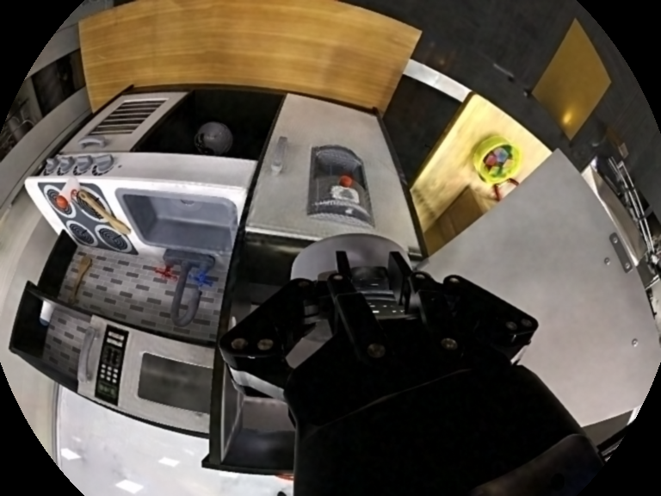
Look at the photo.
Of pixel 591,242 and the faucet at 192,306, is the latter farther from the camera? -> yes
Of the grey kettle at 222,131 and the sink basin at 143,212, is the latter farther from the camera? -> no
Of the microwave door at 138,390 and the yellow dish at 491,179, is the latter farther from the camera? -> yes
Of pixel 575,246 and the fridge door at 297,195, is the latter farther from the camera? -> yes
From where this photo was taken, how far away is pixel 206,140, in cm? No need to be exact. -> 62 cm
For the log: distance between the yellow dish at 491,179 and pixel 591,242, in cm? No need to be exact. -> 42 cm
